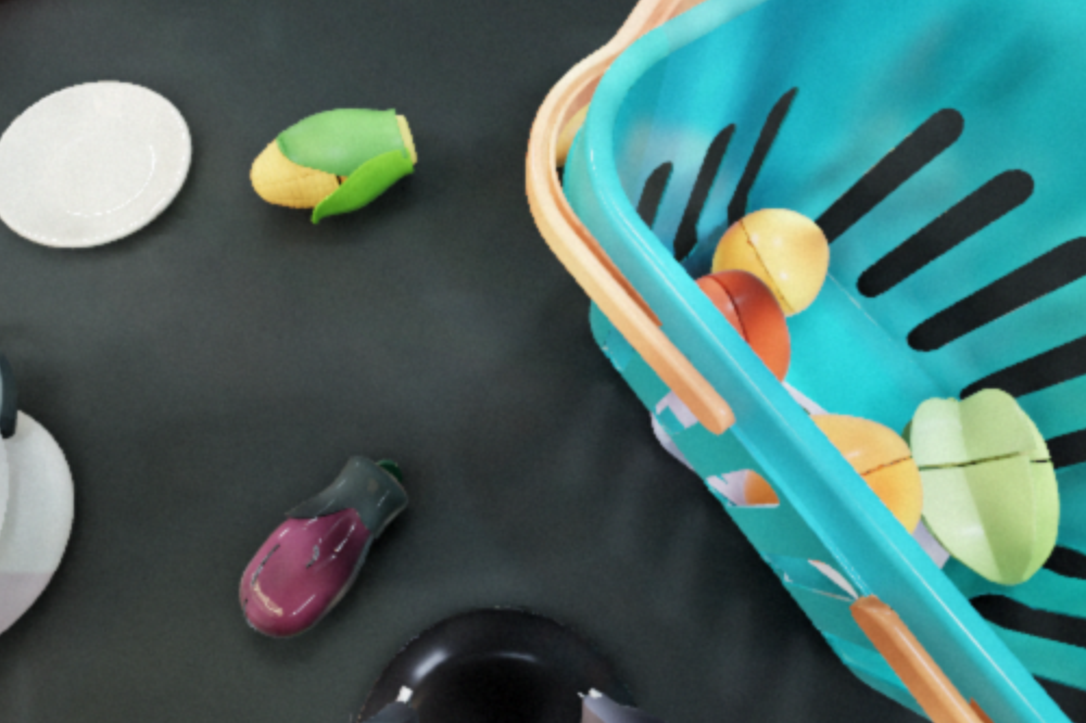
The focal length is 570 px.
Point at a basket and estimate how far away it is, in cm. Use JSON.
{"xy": [824, 24], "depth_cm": 18.9}
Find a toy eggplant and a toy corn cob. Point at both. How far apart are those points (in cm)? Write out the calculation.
Toy eggplant: at (285, 604), depth ≈ 20.2 cm
Toy corn cob: at (348, 153), depth ≈ 25.4 cm
Difference across the image ≈ 18.1 cm
Depth difference = 25.4 − 20.2 = 5.2 cm
Distance = √(difference across the image² + depth difference²) = √(18.1² + 5.2²) = 18.8 cm
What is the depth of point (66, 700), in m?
0.223
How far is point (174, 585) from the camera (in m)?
0.235
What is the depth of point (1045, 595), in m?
0.211
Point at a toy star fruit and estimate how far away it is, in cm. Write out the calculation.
Position in the image: (963, 485)
Opposite edges: (965, 399), (1007, 583)
Apparent size = √((1007 − 965)² + (583 − 399)²) = 189 px
Physical size ≈ 6.9 cm
Depth = focal length × physical size / apparent size = 570 × 6.9 / 189 = 20.8 cm
